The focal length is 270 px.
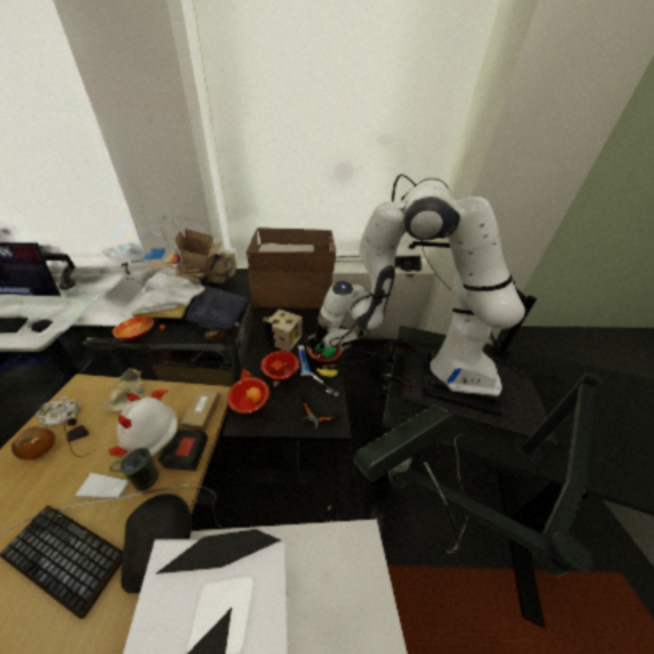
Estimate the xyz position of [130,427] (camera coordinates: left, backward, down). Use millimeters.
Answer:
(640, -821, 315)

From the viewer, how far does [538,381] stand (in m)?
1.12

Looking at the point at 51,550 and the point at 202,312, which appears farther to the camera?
the point at 202,312

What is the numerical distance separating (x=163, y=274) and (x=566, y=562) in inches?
65.93

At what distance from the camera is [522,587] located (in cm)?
140.6

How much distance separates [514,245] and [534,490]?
148.3 cm

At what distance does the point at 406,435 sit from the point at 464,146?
2005mm

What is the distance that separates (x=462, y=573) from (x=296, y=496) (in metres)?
0.83

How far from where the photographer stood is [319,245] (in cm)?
186.6

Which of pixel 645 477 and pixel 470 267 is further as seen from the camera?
pixel 645 477

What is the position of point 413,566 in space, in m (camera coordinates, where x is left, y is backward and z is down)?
(-0.376, -1.429, 1.103)

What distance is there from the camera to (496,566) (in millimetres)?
1474

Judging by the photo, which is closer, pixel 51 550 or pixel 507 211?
pixel 51 550

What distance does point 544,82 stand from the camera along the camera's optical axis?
1.34 meters

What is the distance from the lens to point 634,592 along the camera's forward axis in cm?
147.5

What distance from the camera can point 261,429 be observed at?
3.534 feet

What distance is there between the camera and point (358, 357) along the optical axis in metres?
2.43
